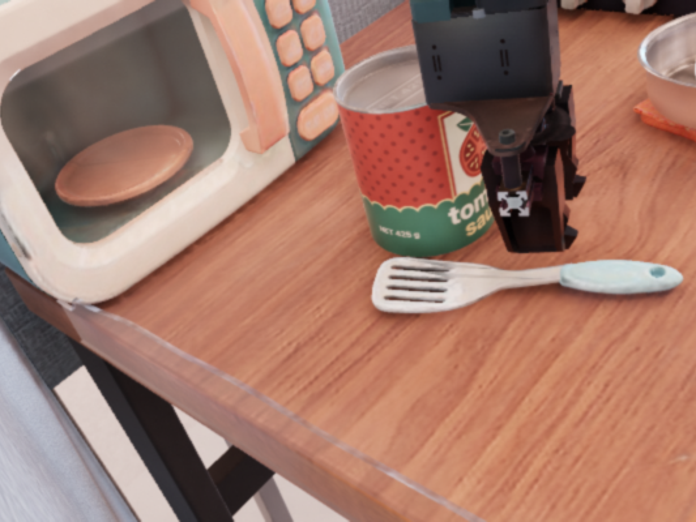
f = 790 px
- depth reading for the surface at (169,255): 425 mm.
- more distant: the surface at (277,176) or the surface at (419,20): The surface at (277,176).
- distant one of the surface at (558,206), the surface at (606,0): The surface at (606,0).
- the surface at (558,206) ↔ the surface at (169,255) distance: 222 mm.
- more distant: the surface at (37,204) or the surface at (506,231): The surface at (37,204).
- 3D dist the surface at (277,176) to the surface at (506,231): 199 mm.
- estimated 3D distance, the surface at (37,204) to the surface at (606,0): 400 mm.
